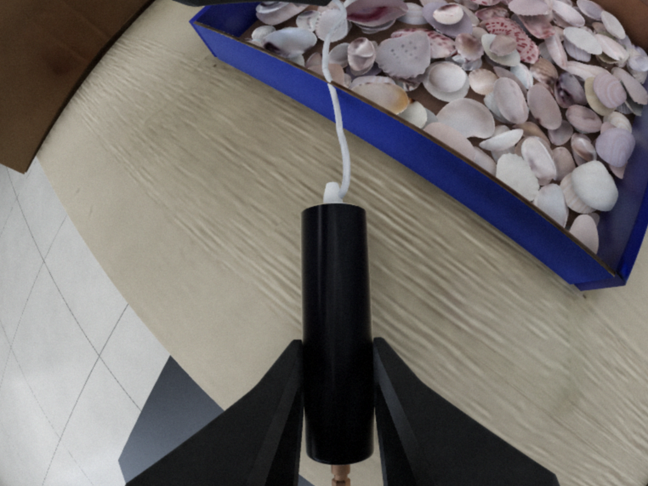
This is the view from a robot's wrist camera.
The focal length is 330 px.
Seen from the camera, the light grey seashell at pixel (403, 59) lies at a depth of 0.16 meters.
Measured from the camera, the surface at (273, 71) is 0.16 meters away.
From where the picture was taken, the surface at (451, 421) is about 0.05 meters away.
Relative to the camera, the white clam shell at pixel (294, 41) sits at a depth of 0.18 meters.
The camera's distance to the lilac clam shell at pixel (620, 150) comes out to 0.12 meters.
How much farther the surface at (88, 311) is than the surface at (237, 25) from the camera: 0.87 meters.
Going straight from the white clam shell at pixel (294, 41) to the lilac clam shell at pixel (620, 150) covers 0.20 meters.
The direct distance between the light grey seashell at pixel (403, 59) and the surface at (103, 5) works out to 0.28 meters.
